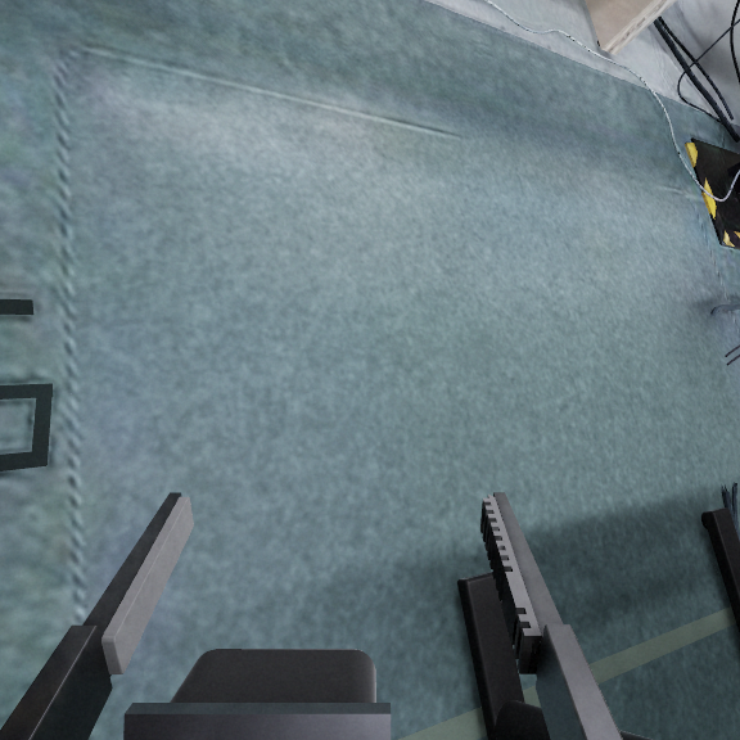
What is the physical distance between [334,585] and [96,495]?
1.011ft

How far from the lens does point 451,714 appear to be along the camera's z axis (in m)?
0.743

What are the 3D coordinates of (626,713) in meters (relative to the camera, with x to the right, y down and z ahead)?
(0.406, 0.544, 0.882)

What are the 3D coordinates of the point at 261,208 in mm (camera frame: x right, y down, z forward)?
(-163, -243, 834)

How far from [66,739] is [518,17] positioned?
162.9 cm

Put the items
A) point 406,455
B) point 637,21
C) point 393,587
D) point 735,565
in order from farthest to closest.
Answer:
point 637,21 → point 735,565 → point 406,455 → point 393,587

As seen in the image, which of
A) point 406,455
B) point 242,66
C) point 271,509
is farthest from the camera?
point 242,66

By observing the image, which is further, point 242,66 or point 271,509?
point 242,66

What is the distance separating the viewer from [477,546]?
841mm

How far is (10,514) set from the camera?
0.578 metres

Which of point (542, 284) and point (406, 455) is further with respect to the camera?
point (542, 284)

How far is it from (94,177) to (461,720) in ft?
2.841

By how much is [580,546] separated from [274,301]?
649 mm

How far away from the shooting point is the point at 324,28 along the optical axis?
1.015 meters

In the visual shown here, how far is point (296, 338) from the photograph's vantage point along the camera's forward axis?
79.8cm

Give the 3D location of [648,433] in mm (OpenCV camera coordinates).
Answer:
(561, 128, 1117)

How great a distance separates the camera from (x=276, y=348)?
0.778 metres

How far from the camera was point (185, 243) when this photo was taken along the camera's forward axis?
759 millimetres

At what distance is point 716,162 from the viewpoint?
1.642m

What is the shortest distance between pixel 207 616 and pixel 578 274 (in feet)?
3.112

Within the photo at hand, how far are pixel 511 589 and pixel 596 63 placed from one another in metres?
1.716

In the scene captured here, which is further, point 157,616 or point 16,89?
point 16,89

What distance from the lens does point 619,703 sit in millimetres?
882
